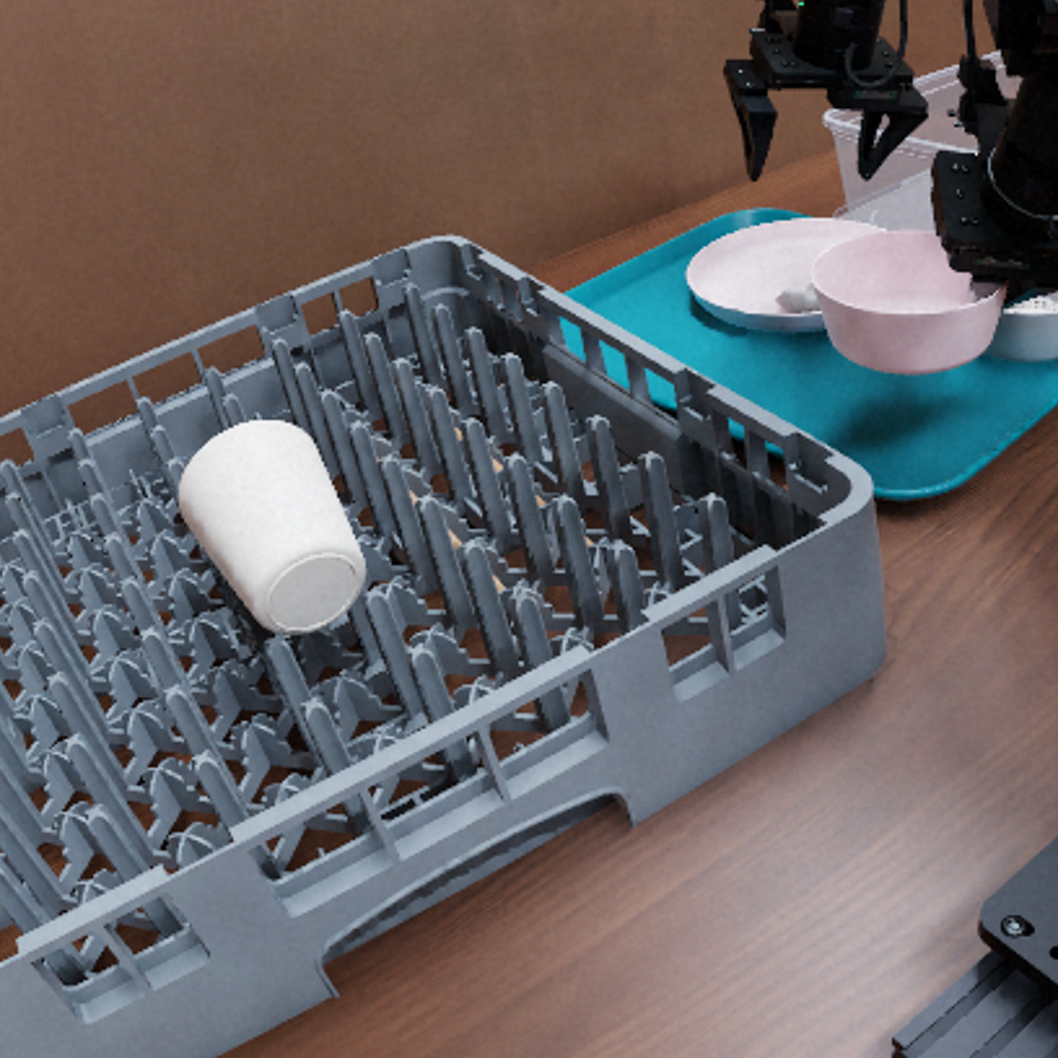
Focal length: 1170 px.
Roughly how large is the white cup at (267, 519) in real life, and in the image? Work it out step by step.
True size ~ 10.5 cm
Opposite edges: (223, 430), (321, 627)
Size in pixels = sqrt((321 - 223)**2 + (627 - 430)**2) = 220 px
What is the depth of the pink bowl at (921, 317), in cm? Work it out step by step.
True size ~ 10.7 cm
Opposite edges: (816, 302), (1002, 302)
Size in pixels = 1002 - 816 = 186 px
Distance from the camera = focal length * true size / size in pixels = 1170 * 10.7 / 186 = 67.3 cm
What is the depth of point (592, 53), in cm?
100.1
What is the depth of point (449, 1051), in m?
0.428
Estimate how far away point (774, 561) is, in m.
0.503
